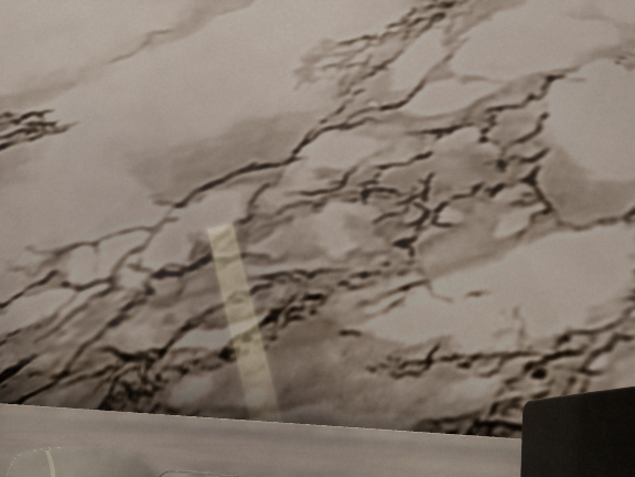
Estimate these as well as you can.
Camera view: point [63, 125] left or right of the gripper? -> left
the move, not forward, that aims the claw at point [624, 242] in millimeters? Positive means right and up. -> (+96, +22)
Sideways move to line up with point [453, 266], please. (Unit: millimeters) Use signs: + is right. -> +51
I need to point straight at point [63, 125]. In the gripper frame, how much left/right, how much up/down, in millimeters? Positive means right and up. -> (-59, +55)
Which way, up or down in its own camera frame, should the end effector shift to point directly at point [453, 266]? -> up
